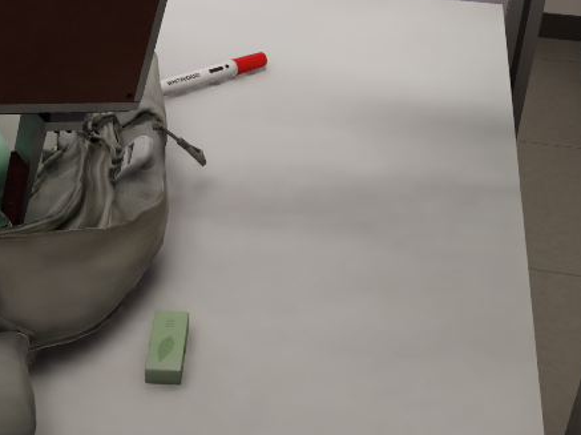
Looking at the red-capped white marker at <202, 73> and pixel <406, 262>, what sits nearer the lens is pixel <406, 262>.
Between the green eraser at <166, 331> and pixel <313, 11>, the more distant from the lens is pixel <313, 11>.
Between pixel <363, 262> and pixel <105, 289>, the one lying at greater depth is pixel <363, 262>.
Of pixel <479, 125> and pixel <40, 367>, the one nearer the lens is pixel <40, 367>.
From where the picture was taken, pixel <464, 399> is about 53cm away.
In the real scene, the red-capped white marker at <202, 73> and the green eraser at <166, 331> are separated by 38cm, point to point.
